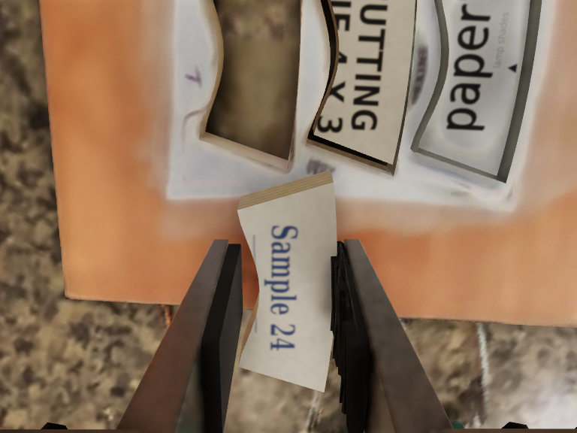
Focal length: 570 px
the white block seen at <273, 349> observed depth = 140 mm
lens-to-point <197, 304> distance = 106 mm
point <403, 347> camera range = 92 mm
